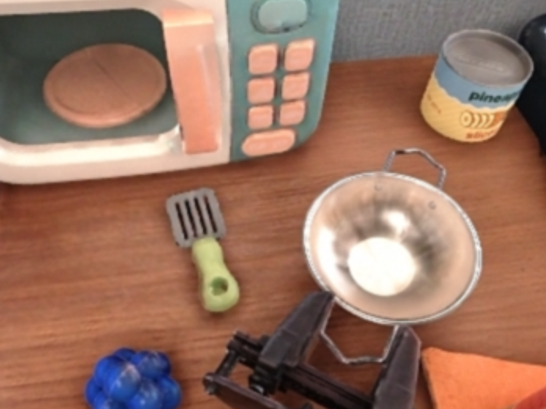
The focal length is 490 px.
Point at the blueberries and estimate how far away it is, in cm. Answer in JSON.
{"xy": [117, 394], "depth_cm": 23.0}
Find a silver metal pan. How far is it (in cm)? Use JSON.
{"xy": [384, 222], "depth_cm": 30.9}
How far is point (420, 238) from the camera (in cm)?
30.1
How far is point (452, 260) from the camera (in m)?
0.284
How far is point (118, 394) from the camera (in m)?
0.230
